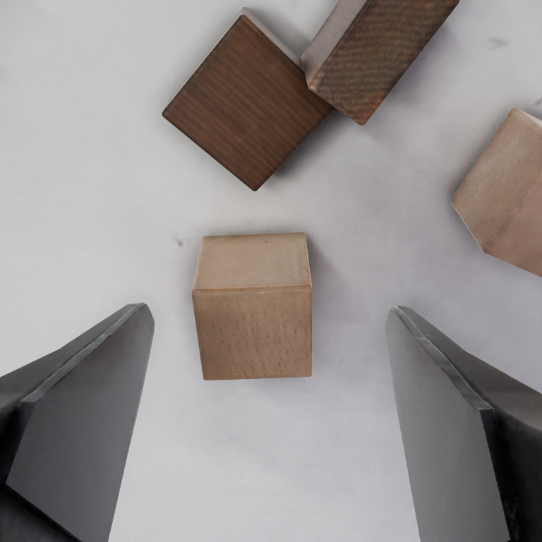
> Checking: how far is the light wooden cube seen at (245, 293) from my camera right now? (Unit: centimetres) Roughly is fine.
14 cm.
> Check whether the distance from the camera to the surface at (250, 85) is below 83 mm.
No.
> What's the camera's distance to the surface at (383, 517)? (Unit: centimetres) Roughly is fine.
24 cm.
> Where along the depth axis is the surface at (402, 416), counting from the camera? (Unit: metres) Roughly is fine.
0.14 m.
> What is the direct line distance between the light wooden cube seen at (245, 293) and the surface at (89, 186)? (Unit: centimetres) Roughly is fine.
6 cm.
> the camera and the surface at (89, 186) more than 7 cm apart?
Yes.
